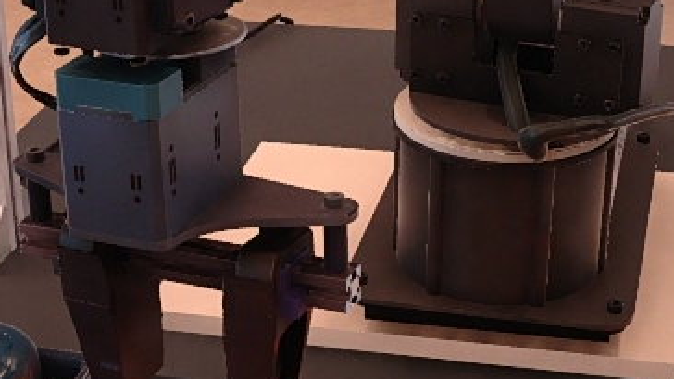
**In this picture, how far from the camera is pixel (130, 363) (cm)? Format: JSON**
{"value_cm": 49.1}

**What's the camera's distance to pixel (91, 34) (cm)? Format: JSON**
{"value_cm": 41.7}

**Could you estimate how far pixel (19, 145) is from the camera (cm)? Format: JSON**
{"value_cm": 99.0}

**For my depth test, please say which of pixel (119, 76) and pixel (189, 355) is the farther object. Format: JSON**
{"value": "pixel (189, 355)"}

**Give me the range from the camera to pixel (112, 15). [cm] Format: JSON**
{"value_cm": 41.3}

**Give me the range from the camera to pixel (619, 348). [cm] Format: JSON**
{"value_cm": 74.5}

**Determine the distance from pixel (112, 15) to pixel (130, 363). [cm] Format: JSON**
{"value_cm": 11.9}

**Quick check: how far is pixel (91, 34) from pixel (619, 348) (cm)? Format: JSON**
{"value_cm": 38.7}

